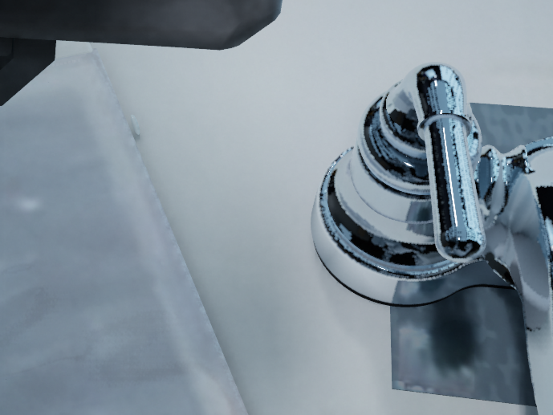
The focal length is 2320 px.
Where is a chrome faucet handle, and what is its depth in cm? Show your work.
Position in the image: (417, 128)
Edge pixels: (350, 166), (479, 161)
Span in the image = √((479 - 350)² + (166 - 161)²) = 129 px
Actual span ≈ 3.9 cm
Depth = focal length · actual span / span in the image = 2320 · 3.9 / 129 = 70.1 cm
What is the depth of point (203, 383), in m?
0.680
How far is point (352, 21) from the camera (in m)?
0.776
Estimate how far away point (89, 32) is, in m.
0.419
